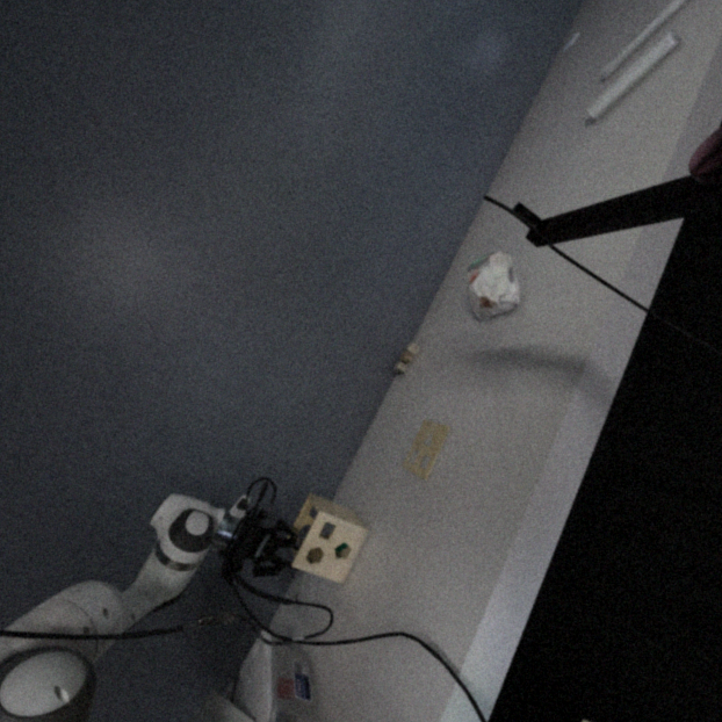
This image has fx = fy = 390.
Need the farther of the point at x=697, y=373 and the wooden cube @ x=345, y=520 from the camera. The point at x=697, y=373
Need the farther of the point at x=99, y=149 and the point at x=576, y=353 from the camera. The point at x=99, y=149
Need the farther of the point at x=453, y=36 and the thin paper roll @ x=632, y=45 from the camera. The point at x=453, y=36
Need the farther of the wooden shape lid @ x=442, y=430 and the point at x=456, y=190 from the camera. The point at x=456, y=190
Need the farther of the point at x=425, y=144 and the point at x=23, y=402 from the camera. The point at x=425, y=144
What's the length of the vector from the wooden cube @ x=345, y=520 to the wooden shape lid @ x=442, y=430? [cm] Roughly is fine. 33 centimeters
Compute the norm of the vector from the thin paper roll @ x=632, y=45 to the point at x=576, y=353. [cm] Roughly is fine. 97 centimeters
